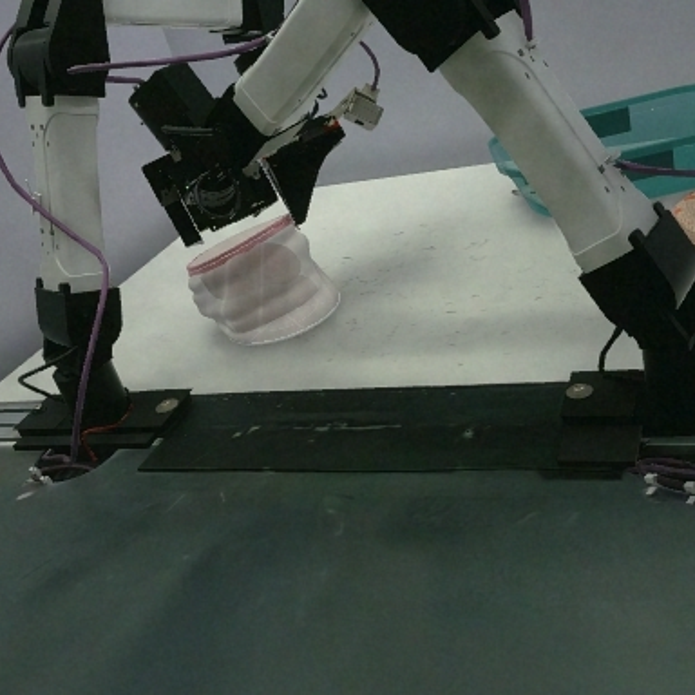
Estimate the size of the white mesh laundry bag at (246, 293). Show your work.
Physical size ≈ 15.7 cm
Opposite edges: (202, 316), (314, 260)
Apparent size = √((314 − 202)² + (316 − 260)²) = 125 px
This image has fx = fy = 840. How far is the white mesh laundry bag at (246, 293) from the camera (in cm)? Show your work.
Depth = focal length × physical size / apparent size = 840 × 15.7 / 125 = 105.5 cm
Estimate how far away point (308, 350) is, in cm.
97.7
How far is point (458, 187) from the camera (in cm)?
136.8
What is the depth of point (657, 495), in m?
0.63
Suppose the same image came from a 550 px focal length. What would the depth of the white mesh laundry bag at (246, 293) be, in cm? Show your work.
Depth = focal length × physical size / apparent size = 550 × 15.7 / 125 = 69.1 cm
